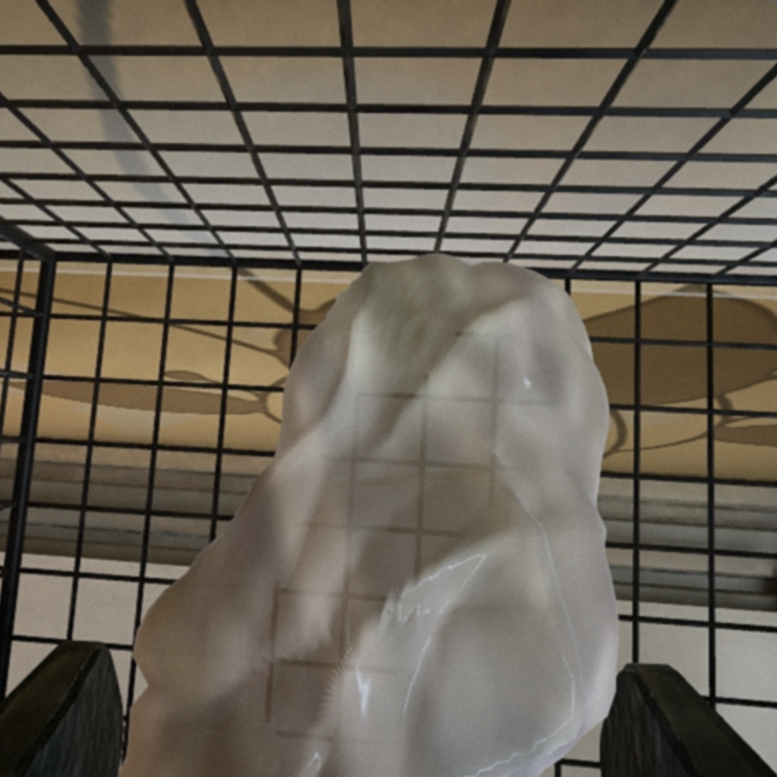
**Question:** In the direction the gripper is pointing, how far off is the spot at x=47, y=440?
**Answer:** 0.033 m

**Question:** Estimate the left/right move needed to align the gripper with the spot at x=47, y=440.
**Answer:** Left 0.047 m

